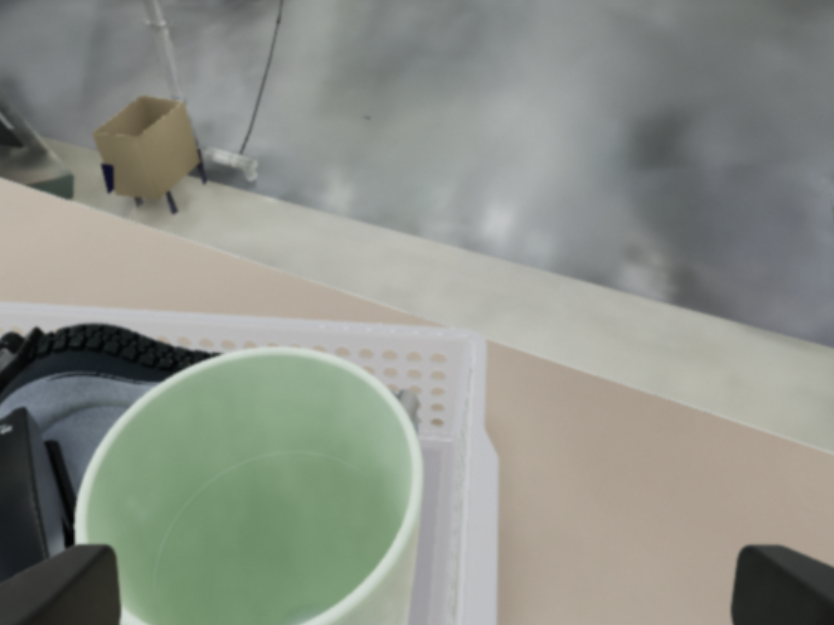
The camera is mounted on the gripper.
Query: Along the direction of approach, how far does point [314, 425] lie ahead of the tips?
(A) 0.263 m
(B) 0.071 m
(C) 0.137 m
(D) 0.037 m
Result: C
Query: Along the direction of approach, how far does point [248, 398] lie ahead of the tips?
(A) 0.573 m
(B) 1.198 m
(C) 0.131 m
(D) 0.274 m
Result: C
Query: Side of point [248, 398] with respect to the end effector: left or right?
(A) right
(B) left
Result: B
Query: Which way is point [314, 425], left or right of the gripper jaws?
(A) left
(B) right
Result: A
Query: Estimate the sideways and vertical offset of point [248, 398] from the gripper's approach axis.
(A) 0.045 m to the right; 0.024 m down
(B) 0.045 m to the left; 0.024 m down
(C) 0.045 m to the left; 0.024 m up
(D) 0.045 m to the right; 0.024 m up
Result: B
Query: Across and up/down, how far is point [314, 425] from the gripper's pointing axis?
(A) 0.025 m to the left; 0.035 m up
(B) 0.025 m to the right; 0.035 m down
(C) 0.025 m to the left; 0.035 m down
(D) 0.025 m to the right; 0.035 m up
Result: C
